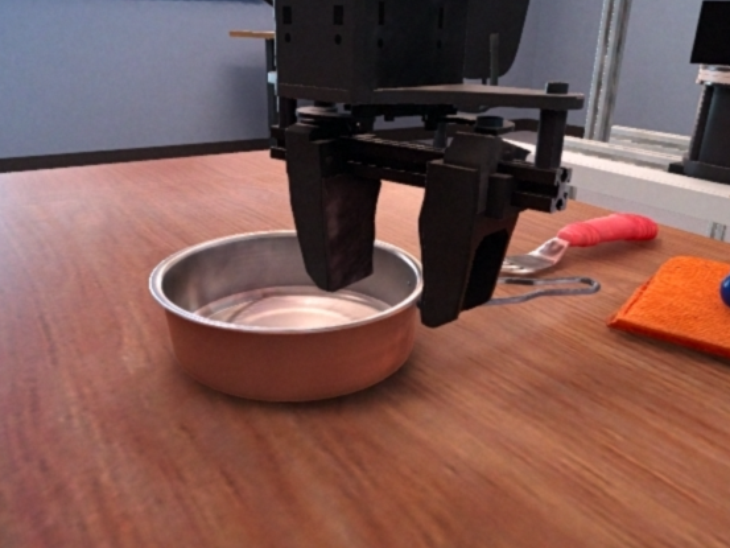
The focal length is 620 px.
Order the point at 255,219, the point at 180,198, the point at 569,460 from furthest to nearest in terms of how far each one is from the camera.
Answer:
the point at 180,198
the point at 255,219
the point at 569,460

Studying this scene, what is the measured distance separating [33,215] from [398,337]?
290 mm

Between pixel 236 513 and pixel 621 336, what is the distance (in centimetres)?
17.0

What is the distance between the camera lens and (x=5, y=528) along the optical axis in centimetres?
14.8

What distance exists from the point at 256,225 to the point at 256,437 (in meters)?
0.216

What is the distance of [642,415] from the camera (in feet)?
0.648

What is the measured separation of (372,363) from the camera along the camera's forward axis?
0.660 feet

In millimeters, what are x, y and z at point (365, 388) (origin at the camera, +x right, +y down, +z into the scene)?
(0, 39, 209)

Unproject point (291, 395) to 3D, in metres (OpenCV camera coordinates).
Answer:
(-0.023, 0.038, 0.194)

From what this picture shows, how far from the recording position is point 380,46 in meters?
0.141

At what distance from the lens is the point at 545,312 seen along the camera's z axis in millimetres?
270

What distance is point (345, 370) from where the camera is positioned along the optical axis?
19.5 centimetres

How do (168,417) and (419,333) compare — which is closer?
(168,417)

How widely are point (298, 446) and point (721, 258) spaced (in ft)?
0.915

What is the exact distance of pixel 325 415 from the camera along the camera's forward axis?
19.4cm

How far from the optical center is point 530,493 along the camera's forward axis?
0.534 ft

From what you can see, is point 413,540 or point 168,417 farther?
point 168,417
